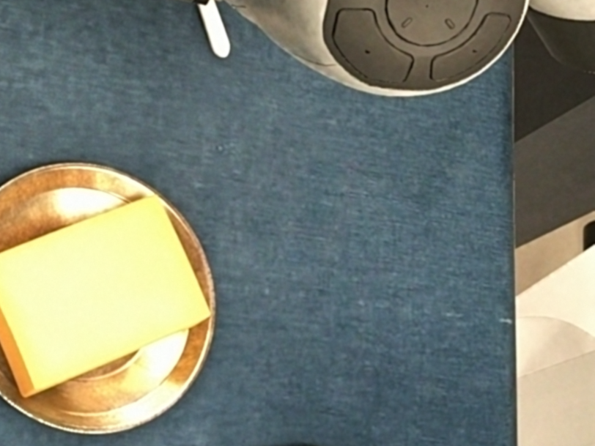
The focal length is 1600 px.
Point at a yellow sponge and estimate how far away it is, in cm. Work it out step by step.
Position in the image: (34, 307)
Edges: (61, 229), (116, 358)
Size in pixels = √((116 - 61)² + (358 - 229)²) = 140 px
Actual size ≈ 6.9 cm
Distance from the camera = focal length × actual size / size in pixels = 1600 × 6.9 / 140 = 78.9 cm
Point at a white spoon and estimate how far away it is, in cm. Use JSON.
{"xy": [215, 23], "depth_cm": 88.7}
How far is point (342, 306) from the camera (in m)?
0.87
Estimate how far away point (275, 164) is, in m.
0.88
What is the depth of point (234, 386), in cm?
83.4
